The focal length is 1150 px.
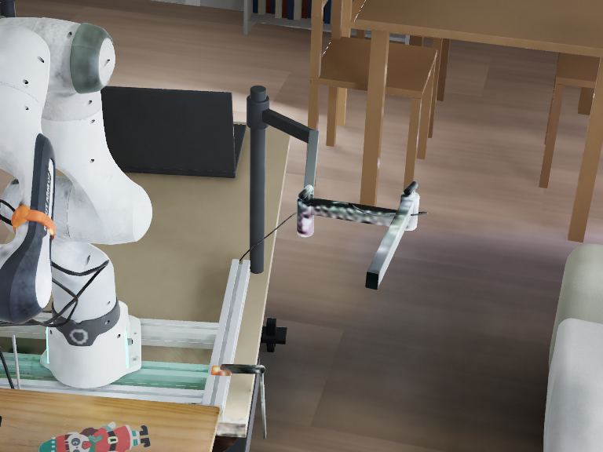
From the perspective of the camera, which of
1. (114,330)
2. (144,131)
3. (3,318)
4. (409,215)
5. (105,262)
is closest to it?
(3,318)

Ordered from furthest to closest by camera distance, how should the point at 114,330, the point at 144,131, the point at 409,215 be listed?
the point at 144,131 > the point at 114,330 > the point at 409,215

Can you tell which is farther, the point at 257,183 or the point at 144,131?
the point at 144,131

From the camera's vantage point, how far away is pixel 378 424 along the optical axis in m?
3.17

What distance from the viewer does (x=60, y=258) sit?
6.378 feet

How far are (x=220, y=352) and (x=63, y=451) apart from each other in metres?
0.53

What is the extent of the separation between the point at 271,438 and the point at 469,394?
60.0cm

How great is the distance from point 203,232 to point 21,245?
114.1 cm

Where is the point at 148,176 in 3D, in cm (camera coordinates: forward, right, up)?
(280.9, -37.4, 12.2)

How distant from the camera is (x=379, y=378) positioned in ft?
10.95

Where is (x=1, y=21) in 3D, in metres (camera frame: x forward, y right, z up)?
(1.691, -0.442, 0.302)

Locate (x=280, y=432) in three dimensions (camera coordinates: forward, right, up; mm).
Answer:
(3126, -57, -565)

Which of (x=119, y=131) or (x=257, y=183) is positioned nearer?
(x=257, y=183)

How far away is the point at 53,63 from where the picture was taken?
166.0cm

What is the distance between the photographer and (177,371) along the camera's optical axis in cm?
211.6

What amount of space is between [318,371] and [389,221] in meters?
1.57

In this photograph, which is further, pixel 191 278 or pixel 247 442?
pixel 247 442

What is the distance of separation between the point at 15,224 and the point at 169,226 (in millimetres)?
1134

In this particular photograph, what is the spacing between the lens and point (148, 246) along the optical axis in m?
2.54

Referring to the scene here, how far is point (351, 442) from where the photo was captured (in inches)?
122.20

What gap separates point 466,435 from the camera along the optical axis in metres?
3.14

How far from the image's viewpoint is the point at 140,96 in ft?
8.65

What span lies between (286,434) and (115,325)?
1180mm
